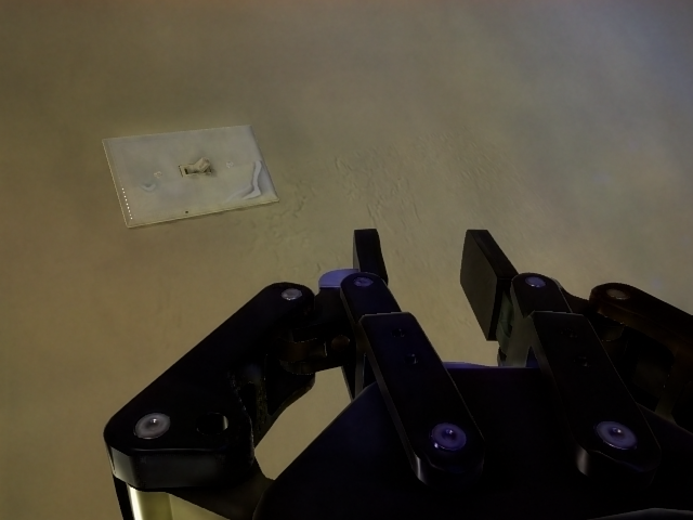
Of pixel [495, 283] and pixel [340, 467], the one with the larger depth is pixel [495, 283].
The vector from pixel [33, 65] to pixel [414, 256] has a length of 364mm.
The vector from pixel [287, 472] to pixel [495, 283] has a length of 83mm.
